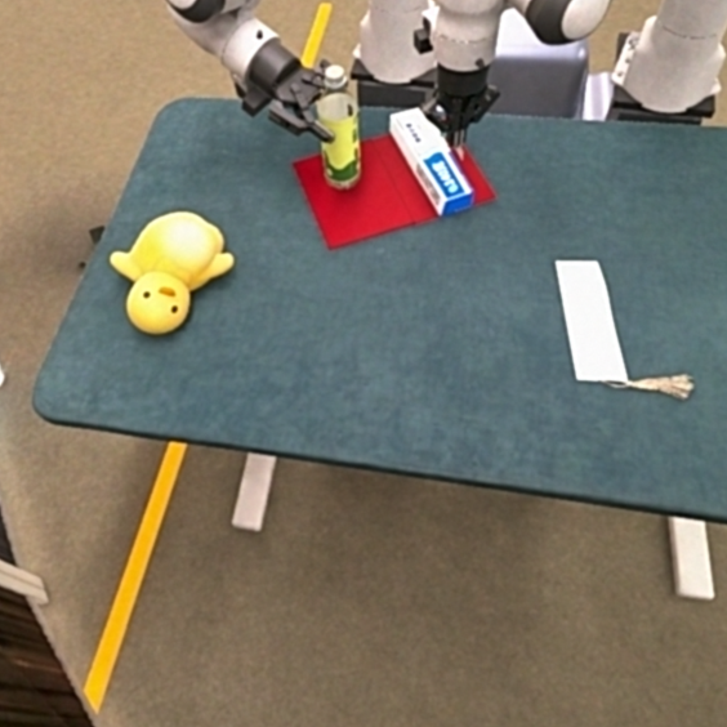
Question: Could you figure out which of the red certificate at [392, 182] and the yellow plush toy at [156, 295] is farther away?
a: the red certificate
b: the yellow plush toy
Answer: a

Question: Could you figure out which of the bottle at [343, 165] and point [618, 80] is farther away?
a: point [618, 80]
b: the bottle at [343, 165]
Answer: a

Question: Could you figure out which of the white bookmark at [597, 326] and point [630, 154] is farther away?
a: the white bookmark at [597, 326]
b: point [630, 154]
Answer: b

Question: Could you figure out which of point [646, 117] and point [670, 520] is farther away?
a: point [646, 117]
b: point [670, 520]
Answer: b

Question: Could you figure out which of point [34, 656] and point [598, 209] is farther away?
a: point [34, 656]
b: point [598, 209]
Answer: a

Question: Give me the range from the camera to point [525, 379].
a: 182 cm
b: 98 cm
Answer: b

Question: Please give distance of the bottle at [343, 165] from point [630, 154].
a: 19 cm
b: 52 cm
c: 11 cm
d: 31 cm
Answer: b

